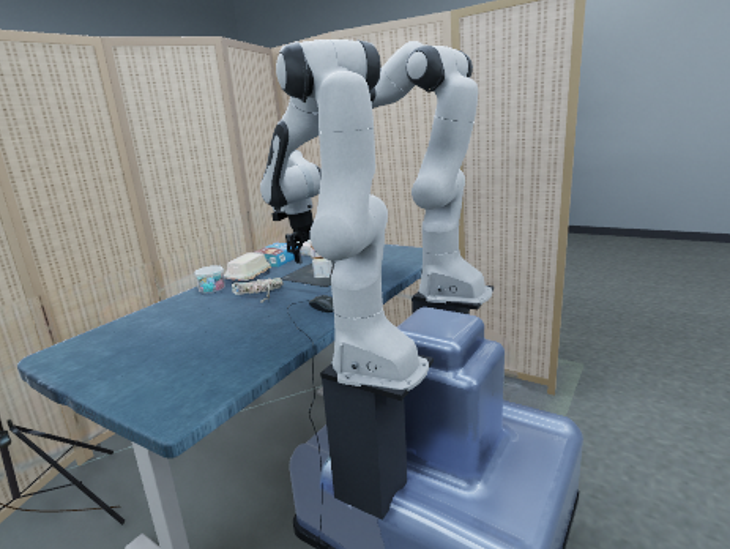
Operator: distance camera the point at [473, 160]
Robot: Roughly 2.11 m
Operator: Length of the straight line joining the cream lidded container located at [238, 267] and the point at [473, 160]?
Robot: Roughly 1.15 m
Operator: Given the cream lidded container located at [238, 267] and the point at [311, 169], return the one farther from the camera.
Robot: The cream lidded container located at [238, 267]
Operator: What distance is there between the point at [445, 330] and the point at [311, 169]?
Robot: Roughly 0.56 m
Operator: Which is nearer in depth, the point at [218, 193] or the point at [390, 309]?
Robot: The point at [218, 193]
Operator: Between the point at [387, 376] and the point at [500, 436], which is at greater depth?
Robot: The point at [500, 436]
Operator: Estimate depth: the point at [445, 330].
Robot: Roughly 1.21 m
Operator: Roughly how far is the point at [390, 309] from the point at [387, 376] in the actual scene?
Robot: Roughly 1.58 m
